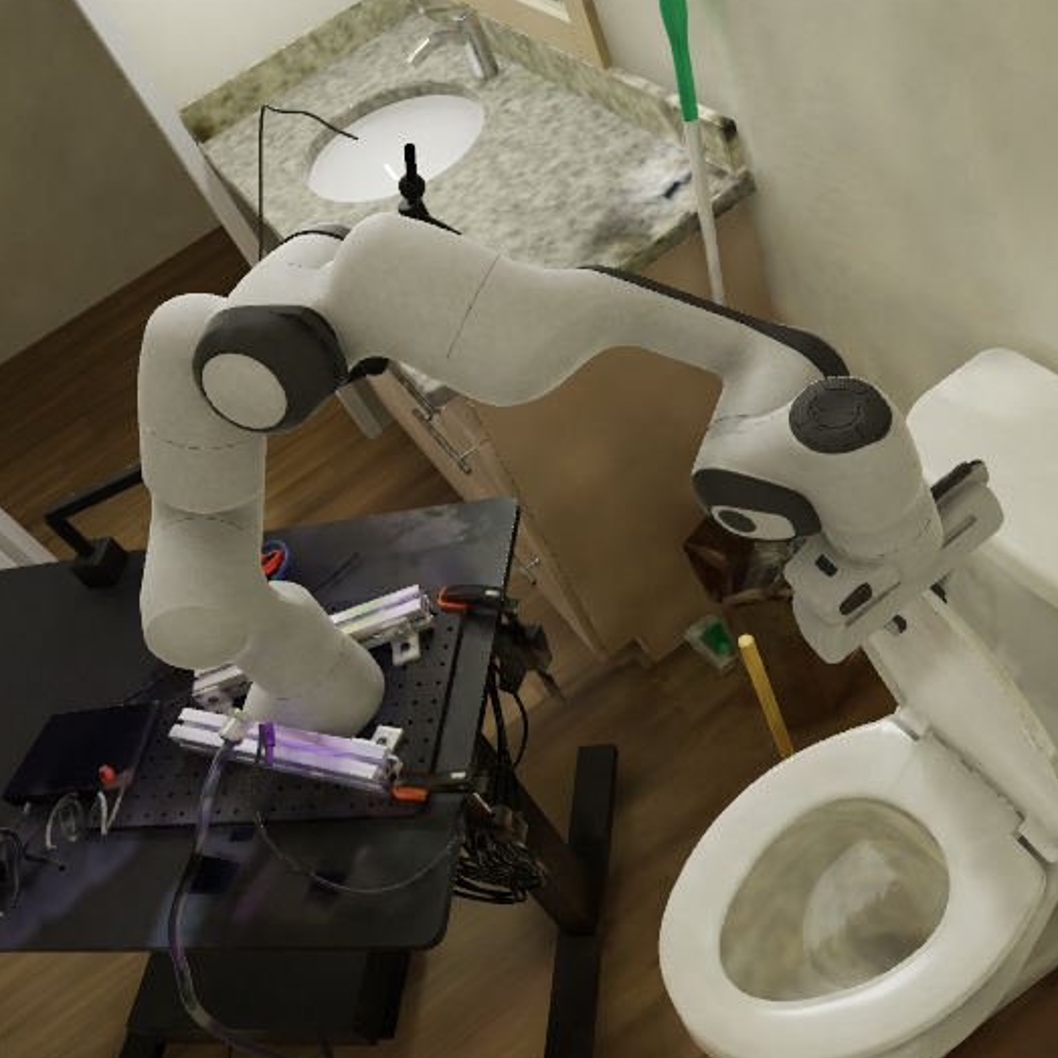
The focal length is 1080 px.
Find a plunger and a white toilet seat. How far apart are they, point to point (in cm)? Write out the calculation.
Plunger: pixel (745, 644), depth ~ 146.8 cm
White toilet seat: pixel (876, 1022), depth ~ 118.9 cm
Offset in the image plane ~ 40.0 cm
Depth offset = 146.8 - 118.9 = 27.9 cm
Straight-line distance = sqrt(offset in the image plane**2 + depth offset**2) = sqrt(40.0**2 + 27.9**2) = 48.8 cm
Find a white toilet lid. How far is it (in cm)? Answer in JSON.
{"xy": [990, 711], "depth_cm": 109.2}
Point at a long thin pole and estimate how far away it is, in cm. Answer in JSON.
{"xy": [676, 15], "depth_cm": 131.1}
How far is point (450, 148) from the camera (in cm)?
213.1
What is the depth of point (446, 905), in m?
1.110
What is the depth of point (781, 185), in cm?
148.8
